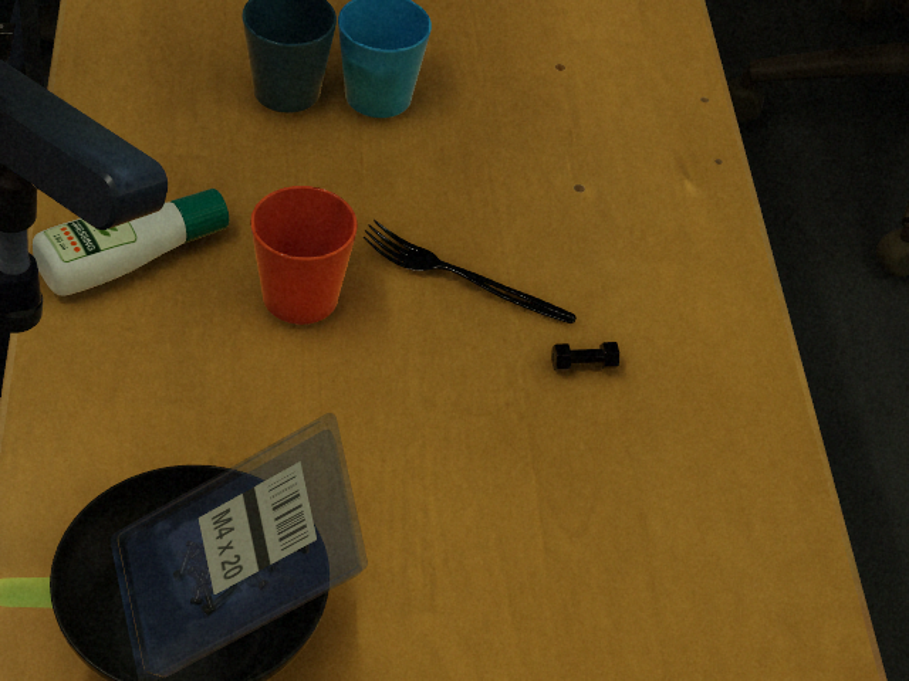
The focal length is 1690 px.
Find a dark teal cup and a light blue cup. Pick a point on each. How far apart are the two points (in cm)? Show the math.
Dark teal cup: at (286, 58), depth ~ 138.6 cm
Light blue cup: at (374, 43), depth ~ 146.1 cm
Gap in the image plane ~ 7.4 cm
Depth gap = 146.1 - 138.6 = 7.5 cm
Distance = sqrt(gap in the image plane**2 + depth gap**2) = sqrt(7.4**2 + 7.5**2) = 10.5 cm
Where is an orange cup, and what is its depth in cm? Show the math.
Position in the image: (284, 236)
Edges: (297, 185), (320, 320)
Span in the image = sqrt((320 - 297)**2 + (320 - 185)**2) = 137 px
Actual span ~ 10.3 cm
Depth = focal length * actual span / span in the image = 1690 * 10.3 / 137 = 127.1 cm
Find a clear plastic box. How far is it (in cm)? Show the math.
Position in the image: (227, 556)
Edges: (125, 610), (352, 489)
Span in the image = sqrt((352 - 125)**2 + (610 - 489)**2) = 257 px
Actual span ~ 16.1 cm
Depth = focal length * actual span / span in the image = 1690 * 16.1 / 257 = 105.9 cm
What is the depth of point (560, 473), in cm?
121.2
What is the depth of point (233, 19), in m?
1.525
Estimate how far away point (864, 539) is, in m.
2.137
